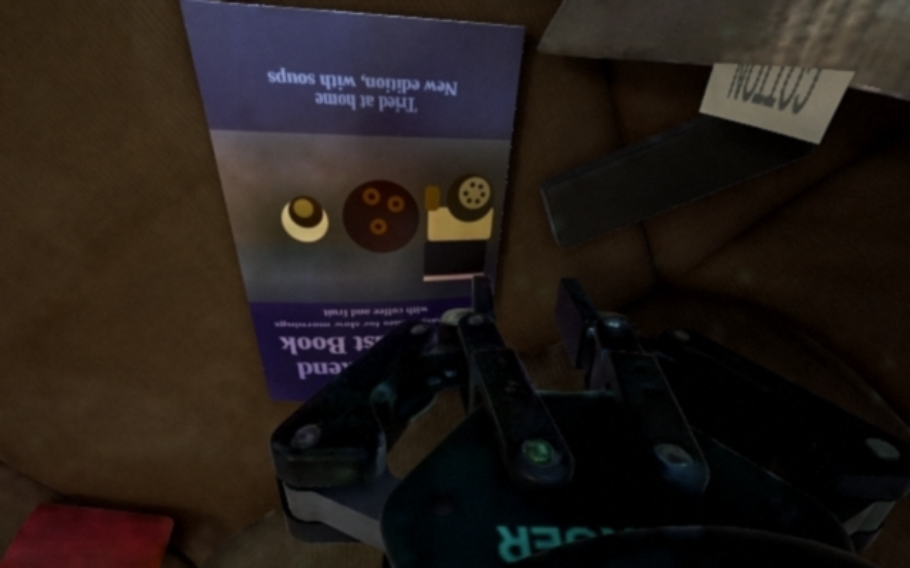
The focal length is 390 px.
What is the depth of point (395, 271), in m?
0.237
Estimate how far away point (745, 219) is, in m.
0.255
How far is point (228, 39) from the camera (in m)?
0.174
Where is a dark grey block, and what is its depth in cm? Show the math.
Location: (606, 196)
Endpoints: (661, 132), (688, 201)
Size in the image = √((688 - 661)² + (201 - 132)²) = 74 px
Physical size ≈ 4.3 cm
Depth = focal length · physical size / size in the image = 390 · 4.3 / 74 = 22.7 cm
